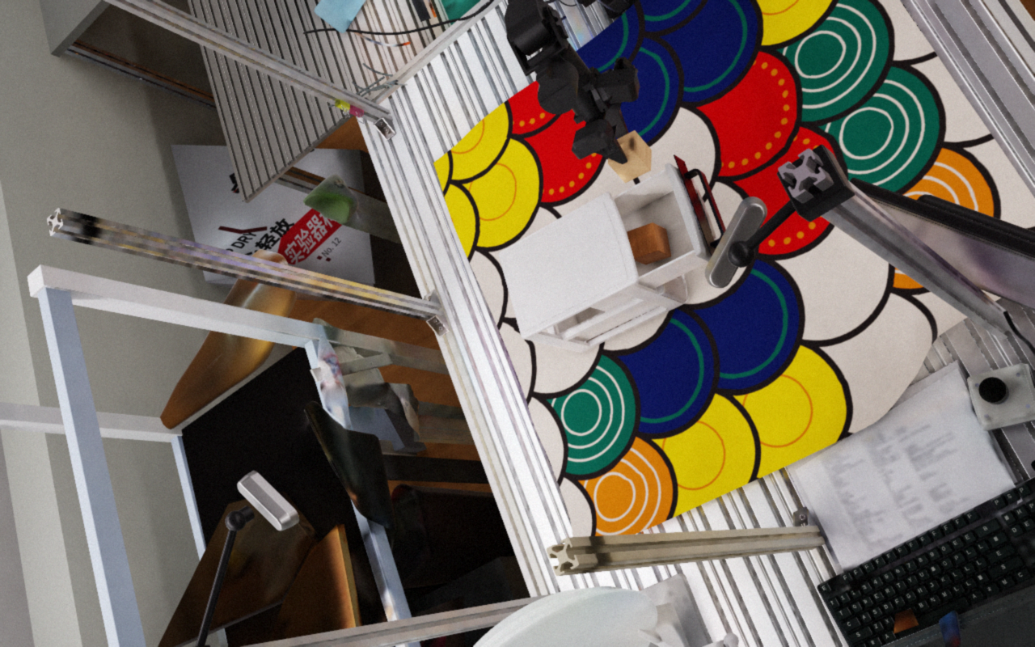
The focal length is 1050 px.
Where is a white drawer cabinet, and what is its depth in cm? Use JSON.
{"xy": [557, 274], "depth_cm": 176.6}
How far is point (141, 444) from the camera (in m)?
2.76
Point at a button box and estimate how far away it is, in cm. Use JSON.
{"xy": [997, 405], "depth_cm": 148.7}
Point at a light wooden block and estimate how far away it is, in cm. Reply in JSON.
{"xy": [637, 150], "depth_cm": 165.0}
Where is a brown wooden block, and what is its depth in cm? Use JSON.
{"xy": [653, 247], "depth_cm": 171.8}
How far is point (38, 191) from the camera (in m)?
2.92
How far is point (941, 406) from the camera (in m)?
1.57
